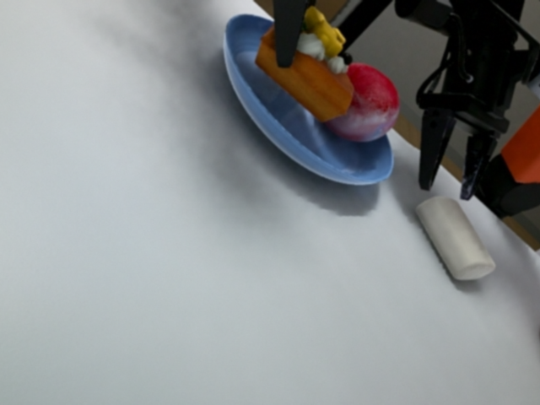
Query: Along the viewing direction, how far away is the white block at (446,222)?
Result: 43.4 centimetres
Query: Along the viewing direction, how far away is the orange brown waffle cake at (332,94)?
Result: 35.3 centimetres
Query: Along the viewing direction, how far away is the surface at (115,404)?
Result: 17.4 centimetres
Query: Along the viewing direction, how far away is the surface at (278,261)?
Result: 28.2 centimetres
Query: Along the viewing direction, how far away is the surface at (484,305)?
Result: 43.9 centimetres
